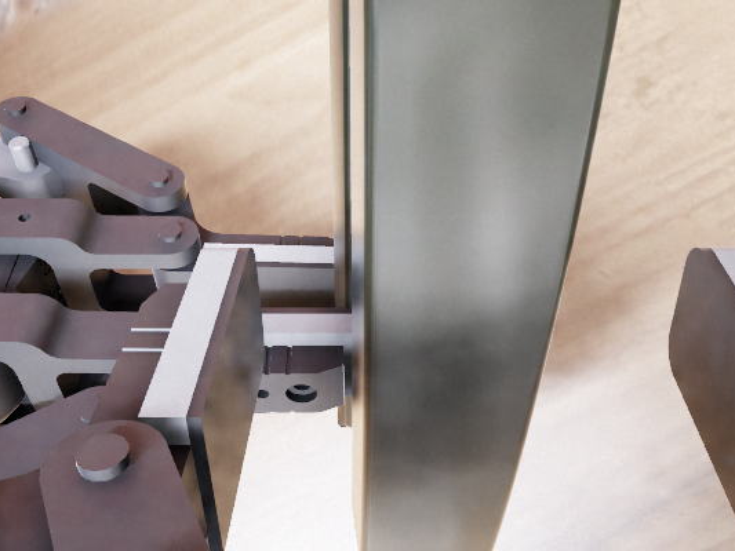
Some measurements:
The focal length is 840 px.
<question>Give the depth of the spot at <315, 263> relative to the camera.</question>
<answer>181mm.</answer>
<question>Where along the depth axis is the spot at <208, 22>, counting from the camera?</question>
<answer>335mm.</answer>
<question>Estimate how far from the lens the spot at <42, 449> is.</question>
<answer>149mm.</answer>
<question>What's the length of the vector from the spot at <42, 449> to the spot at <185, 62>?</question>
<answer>218mm.</answer>
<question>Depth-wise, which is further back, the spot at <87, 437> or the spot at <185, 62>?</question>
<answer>The spot at <185, 62>.</answer>
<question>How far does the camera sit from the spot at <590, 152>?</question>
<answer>107mm.</answer>
